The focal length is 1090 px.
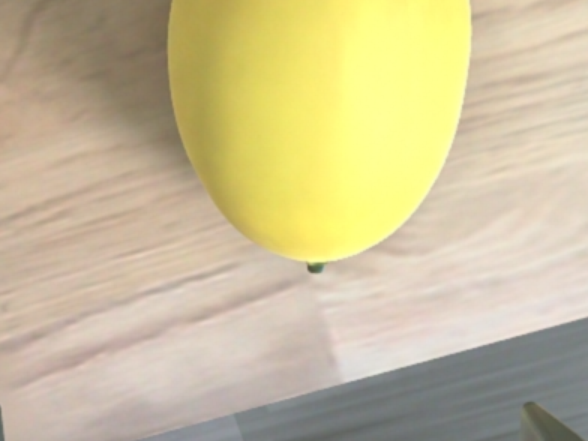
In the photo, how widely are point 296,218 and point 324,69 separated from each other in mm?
35

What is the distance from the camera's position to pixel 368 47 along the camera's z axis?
0.21m

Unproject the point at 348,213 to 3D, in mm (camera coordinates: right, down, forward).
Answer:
(12, -1, 231)

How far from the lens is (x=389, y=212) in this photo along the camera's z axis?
235mm

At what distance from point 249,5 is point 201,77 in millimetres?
19

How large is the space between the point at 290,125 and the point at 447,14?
0.129 feet

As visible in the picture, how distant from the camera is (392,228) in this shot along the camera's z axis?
244 mm

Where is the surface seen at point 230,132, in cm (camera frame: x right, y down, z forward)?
(-1.3, -1.8, 22.4)

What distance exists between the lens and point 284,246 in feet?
0.80

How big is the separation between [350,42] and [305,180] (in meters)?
0.03

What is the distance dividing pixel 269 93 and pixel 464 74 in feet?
0.15

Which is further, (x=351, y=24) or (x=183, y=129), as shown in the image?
(x=183, y=129)

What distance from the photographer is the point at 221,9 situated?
21.6 cm

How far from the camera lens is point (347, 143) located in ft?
0.72

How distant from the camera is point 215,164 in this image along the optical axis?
0.758 ft

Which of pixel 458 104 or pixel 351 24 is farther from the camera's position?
pixel 458 104

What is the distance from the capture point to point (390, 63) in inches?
8.47

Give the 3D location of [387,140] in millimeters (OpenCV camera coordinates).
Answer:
(19, -16, 222)

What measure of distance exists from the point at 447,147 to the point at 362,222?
0.03 m

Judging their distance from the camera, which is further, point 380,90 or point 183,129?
point 183,129

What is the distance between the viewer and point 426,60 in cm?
22.0
